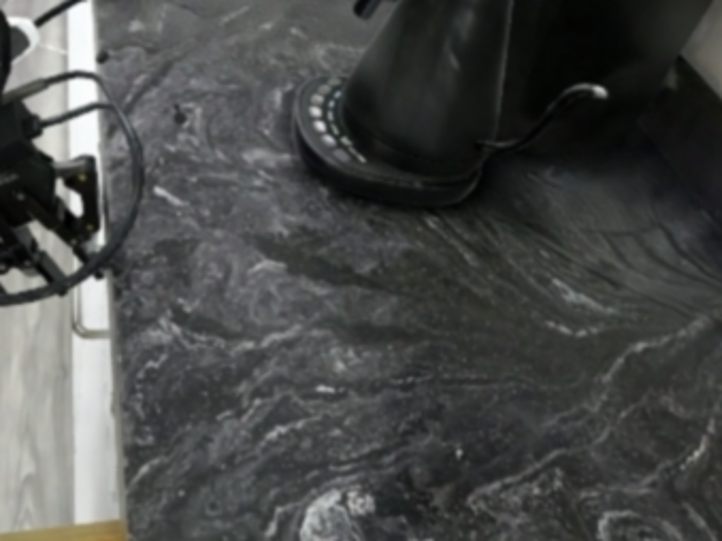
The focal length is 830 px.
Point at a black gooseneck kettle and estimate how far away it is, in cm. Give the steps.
Position in the image: (414, 116)
Endpoints: (400, 170), (513, 3)
Size in pixels = √((513 − 400)² + (170 − 3)²) = 202 px
Real size ≈ 16.7 cm
Distance from the camera = focal length × real size / size in pixels = 830 × 16.7 / 202 = 68.6 cm
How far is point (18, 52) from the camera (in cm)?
60.8
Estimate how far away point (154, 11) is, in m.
0.839
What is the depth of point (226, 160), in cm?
70.0
